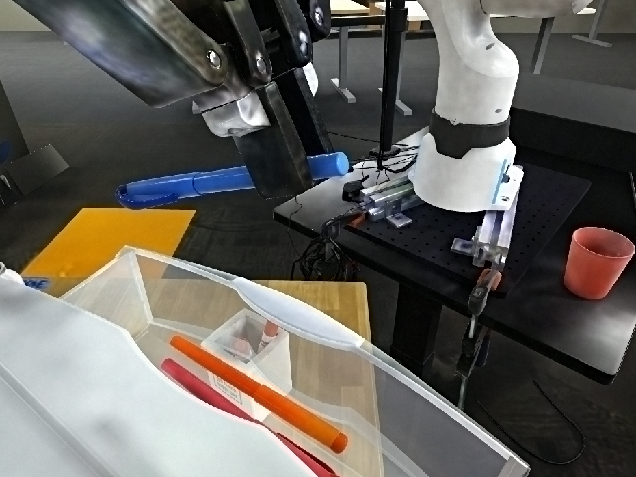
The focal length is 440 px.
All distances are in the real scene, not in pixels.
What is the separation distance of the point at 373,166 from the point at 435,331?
386mm

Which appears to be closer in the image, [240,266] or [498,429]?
[498,429]

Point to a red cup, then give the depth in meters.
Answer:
[589, 276], 0.604 meters

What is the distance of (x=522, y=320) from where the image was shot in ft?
1.959

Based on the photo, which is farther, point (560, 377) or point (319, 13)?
point (560, 377)

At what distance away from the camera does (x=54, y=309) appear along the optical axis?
20.7 centimetres

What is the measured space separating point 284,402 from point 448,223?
0.592 meters

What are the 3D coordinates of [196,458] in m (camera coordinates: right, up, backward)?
(-0.041, -0.074, -0.148)

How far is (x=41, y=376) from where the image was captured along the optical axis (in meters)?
0.176

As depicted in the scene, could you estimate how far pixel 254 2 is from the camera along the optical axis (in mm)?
145

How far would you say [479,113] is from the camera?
0.629 m

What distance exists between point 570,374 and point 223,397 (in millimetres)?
1539

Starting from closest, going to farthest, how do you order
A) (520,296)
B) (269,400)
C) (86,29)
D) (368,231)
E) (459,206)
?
1. (86,29)
2. (269,400)
3. (520,296)
4. (459,206)
5. (368,231)

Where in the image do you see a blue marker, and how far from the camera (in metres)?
(235, 180), 0.180 metres

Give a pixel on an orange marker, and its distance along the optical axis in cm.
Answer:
[235, 378], 26.5 cm

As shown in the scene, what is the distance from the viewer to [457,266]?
26.51 inches

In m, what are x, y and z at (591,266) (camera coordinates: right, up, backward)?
(0.370, -0.038, -0.594)

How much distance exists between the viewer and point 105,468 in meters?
0.146

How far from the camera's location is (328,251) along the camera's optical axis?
2.465ft

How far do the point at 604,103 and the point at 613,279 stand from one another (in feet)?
2.238
